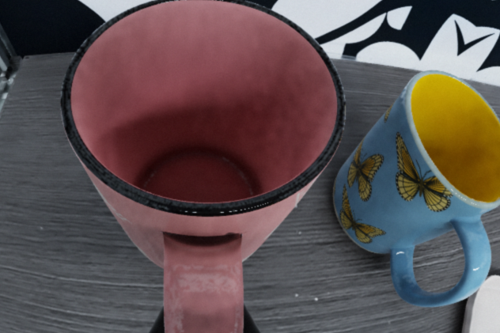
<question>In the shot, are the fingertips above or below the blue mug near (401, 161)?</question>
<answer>below</answer>
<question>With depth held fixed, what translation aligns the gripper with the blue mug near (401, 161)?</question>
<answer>right: 10.0 centimeters / up: 2.5 centimeters</answer>
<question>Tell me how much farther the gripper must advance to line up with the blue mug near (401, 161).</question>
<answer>5.7 centimeters</answer>
